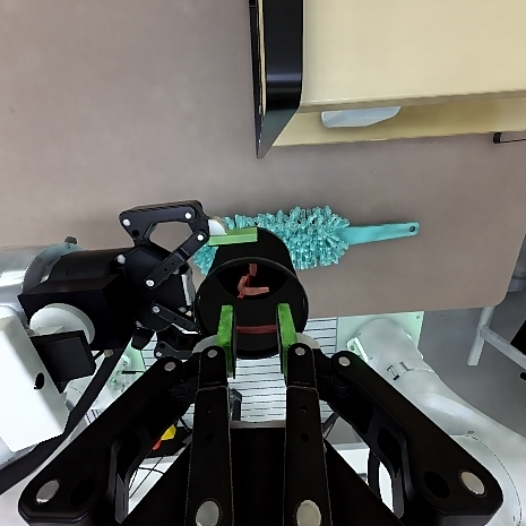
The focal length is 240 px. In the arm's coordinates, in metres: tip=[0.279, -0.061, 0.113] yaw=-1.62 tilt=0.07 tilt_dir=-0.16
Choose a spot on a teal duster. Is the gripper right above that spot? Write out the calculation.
Teal duster: at (319, 236)
Where the gripper would land: (255, 265)
Error right in the picture ≈ 0.105 m
Error up in the picture ≈ -0.014 m, after correcting for the viewing angle (in raw pixels, the point is above the landing spot)
Picture right, in the arm's axes = (cos(yaw), sin(yaw)) = (cos(-1.62), sin(-1.62)) = (-0.049, -0.999)
Picture up, in the arm's axes = (-sin(yaw), cos(yaw)) = (0.999, -0.049)
Move = error right · picture right + error up · picture up = 0.105 · (-0.049, -0.999) + (-0.014) · (0.999, -0.049) = (-0.019, -0.104) m
Goal = tip + move = (0.279, -0.061) + (-0.019, -0.104) = (0.260, -0.165) m
Length of the move = √((-0.019)² + (-0.104)²) = 0.106 m
Lined up (within 0.02 m)? 0.106 ≥ 0.02, so no
